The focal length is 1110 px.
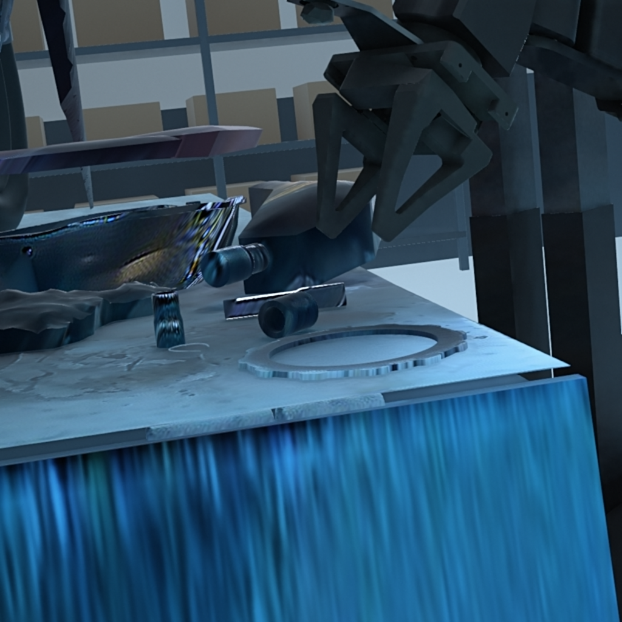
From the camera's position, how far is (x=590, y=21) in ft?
2.295

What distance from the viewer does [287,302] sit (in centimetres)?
66.5

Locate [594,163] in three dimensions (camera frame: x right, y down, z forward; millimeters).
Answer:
(318, -166, 1247)

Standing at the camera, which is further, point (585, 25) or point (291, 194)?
point (291, 194)

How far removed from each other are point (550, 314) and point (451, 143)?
0.695 meters

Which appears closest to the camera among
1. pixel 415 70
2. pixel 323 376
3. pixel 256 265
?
pixel 323 376

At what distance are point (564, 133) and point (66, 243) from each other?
1.958 ft

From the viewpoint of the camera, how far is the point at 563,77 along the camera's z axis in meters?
0.747

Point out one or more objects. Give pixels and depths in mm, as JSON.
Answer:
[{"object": "small shiny socket", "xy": [162, 310], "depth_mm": 672}, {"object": "dark rag", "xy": [39, 326], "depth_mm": 721}, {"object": "small dark cylinder", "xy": [296, 306], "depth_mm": 668}, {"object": "toothed ring", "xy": [252, 362], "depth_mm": 588}]

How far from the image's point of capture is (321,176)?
24.86 inches

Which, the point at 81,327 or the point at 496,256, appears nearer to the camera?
the point at 81,327

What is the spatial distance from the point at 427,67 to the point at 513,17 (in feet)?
0.207

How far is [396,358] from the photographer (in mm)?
560

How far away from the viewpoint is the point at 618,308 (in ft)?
4.250

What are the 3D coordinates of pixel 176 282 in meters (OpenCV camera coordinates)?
(-0.111, -0.023, 0.921)

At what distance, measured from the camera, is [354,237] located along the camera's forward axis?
2.838 feet

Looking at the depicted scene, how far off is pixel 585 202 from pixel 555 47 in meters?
0.574

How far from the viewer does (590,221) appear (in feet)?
4.057
